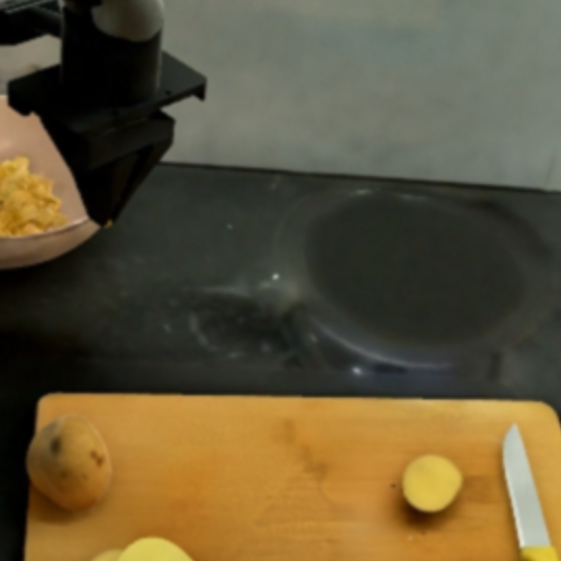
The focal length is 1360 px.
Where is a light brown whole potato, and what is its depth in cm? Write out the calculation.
Position in the image: (81, 464)
Opposite edges: (39, 430), (103, 494)
Apparent size = √((103 - 39)² + (494 - 430)²) = 91 px
Real size ≈ 5.3 cm
Distance = focal length × real size / apparent size = 1360 × 5.3 / 91 = 79.2 cm
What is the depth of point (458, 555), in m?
0.778
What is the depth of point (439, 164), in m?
1.094
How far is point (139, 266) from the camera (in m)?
0.962
